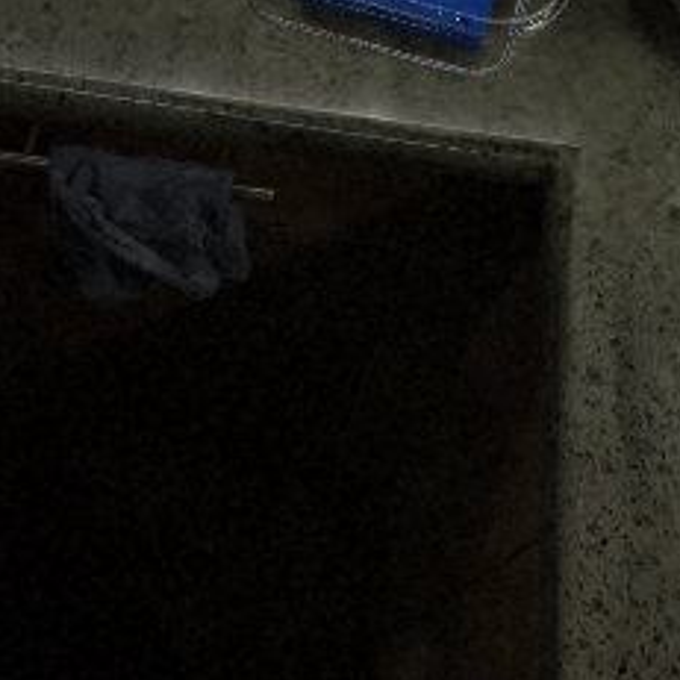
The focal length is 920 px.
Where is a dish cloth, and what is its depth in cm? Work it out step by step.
Location: (160, 213)
Endpoints: (53, 226), (244, 214)
Size in the image = sqrt((244 - 53)^2 + (226 - 214)^2) = 191 px
Actual size ≈ 13.2 cm
Distance = focal length * actual size / size in the image = 920 * 13.2 / 191 = 63.6 cm
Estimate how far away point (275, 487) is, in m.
1.318
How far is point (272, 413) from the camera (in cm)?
106.3
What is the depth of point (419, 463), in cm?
103.4
